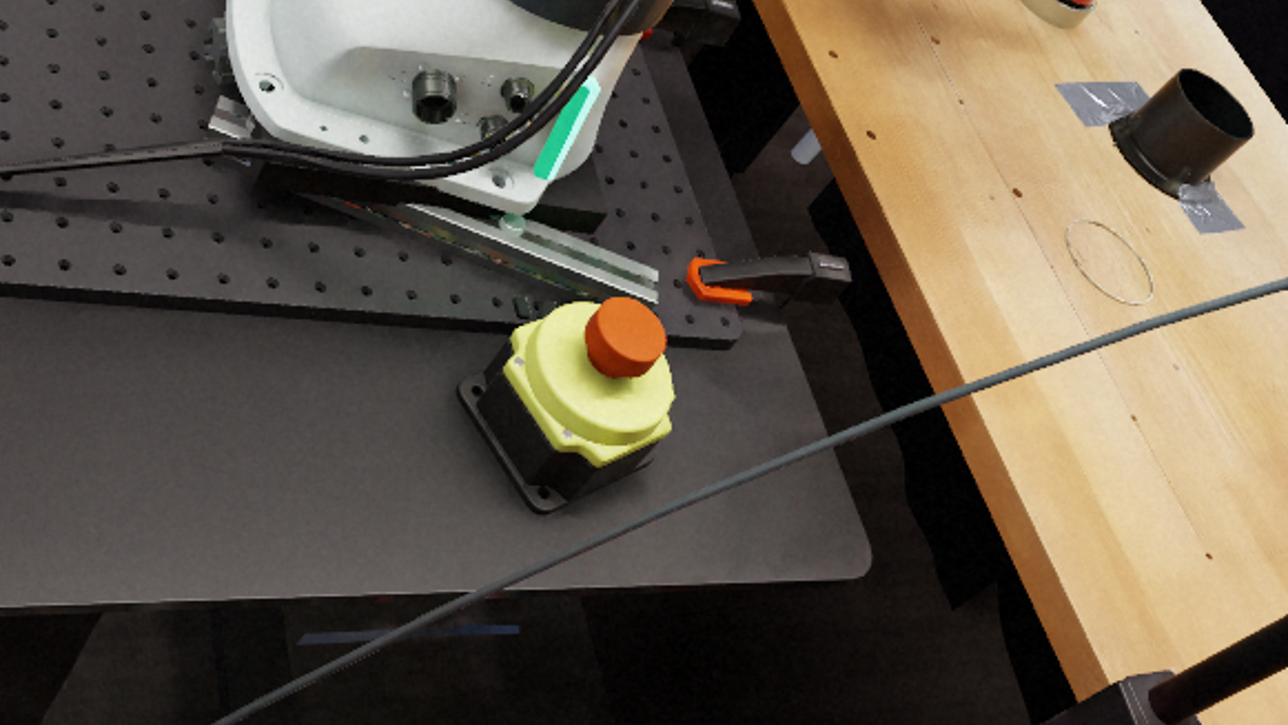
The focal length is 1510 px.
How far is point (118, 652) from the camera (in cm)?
149.2
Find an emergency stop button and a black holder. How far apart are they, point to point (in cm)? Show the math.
Emergency stop button: pixel (588, 369), depth ≈ 75.3 cm
Black holder: pixel (1184, 107), depth ≈ 121.9 cm
Offset across the image ≈ 50.9 cm
Depth offset = 121.9 − 75.3 = 46.6 cm
Total distance = √(offset across the image² + depth offset²) = √(50.9² + 46.6²) = 69.0 cm
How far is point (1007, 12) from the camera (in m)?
1.321
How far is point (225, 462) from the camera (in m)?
0.699
